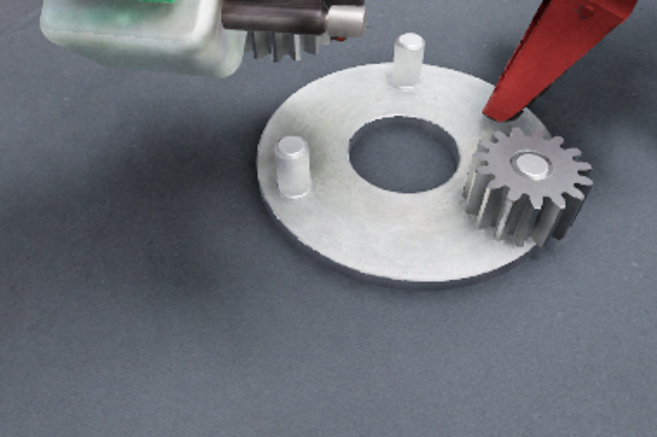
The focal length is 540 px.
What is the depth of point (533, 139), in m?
0.213
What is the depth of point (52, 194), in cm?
26.6
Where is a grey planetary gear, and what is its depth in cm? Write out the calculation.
Location: (547, 216)
Endpoints: (513, 243), (541, 131)
Apparent size = sqrt((541 - 513)^2 + (243 - 131)^2) = 115 px
Real size ≈ 4.6 cm
Depth = focal length * real size / apparent size = 540 * 4.6 / 115 = 21.6 cm
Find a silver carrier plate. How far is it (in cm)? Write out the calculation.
Location: (325, 196)
Endpoints: (290, 96), (528, 256)
Apparent size = sqrt((528 - 290)^2 + (256 - 96)^2) = 287 px
Real size ≈ 13.5 cm
Depth = focal length * real size / apparent size = 540 * 13.5 / 287 = 25.4 cm
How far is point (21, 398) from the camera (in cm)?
19.6
